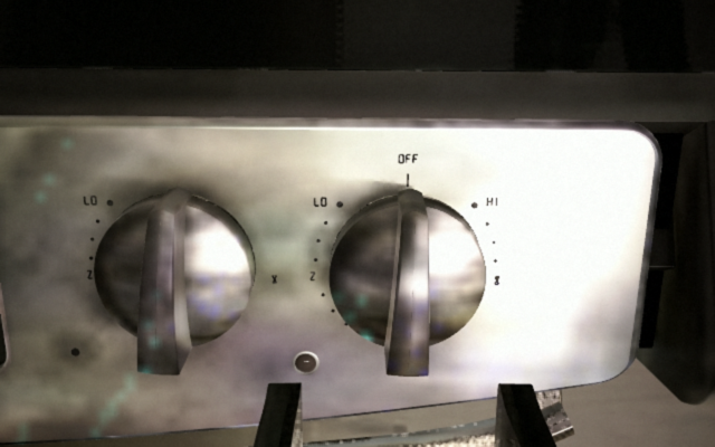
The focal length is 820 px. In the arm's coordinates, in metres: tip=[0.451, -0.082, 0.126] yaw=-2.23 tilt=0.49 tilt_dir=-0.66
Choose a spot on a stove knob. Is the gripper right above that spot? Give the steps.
Stove knob: at (165, 268)
Spot straight below the gripper: (382, 388)
Gap right in the picture ≈ -0.066 m
Gap up in the picture ≈ 0.038 m
Picture right, in the arm's axes = (cos(yaw), sin(yaw)) = (cos(-2.23), sin(-2.23)) = (-0.612, -0.790)
Picture up, in the arm's axes = (-sin(yaw), cos(yaw)) = (0.790, -0.612)
Move = gap right * picture right + gap up * picture up = -0.066 * (-0.612, -0.790) + 0.038 * (0.790, -0.612) = (0.070, 0.029) m
Goal = tip + move = (0.451, -0.082) + (0.070, 0.029) = (0.521, -0.053) m
Length of the move = sqrt(0.070^2 + 0.029^2) = 0.076 m
Lined up (within 0.02 m)? 0.076 >= 0.02, so no
